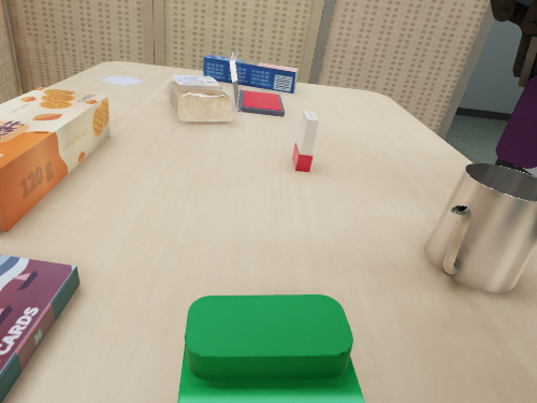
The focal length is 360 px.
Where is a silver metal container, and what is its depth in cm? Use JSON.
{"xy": [498, 224], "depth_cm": 25.8}
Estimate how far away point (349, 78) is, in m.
1.211
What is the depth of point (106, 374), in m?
0.190
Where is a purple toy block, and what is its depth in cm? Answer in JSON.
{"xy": [522, 142], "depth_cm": 24.2}
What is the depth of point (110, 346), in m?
0.205
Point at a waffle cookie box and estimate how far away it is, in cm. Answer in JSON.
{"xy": [46, 140], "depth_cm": 32.1}
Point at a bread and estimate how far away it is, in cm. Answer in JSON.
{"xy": [212, 105], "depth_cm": 54.3}
